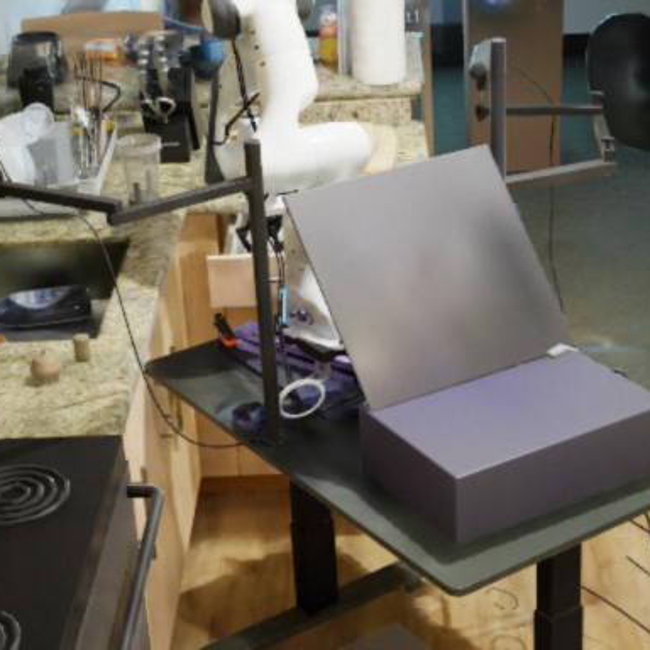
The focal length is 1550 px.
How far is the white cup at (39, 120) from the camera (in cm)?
341.9
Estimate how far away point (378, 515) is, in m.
2.518
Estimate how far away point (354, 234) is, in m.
2.673
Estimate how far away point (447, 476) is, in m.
2.384
